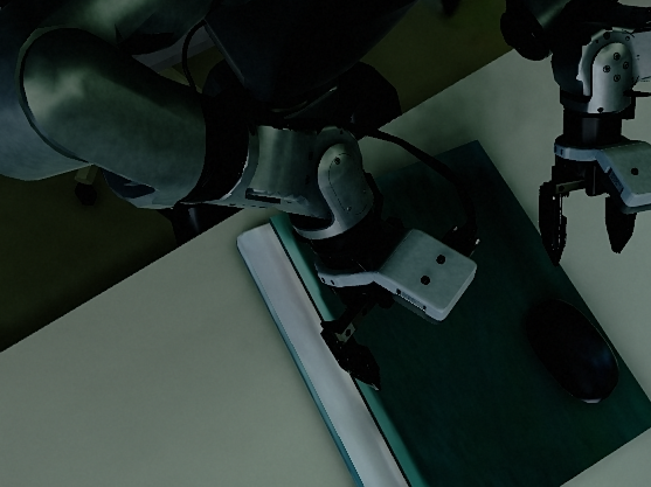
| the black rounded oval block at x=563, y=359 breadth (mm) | 61 |
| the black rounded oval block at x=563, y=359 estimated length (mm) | 104 |
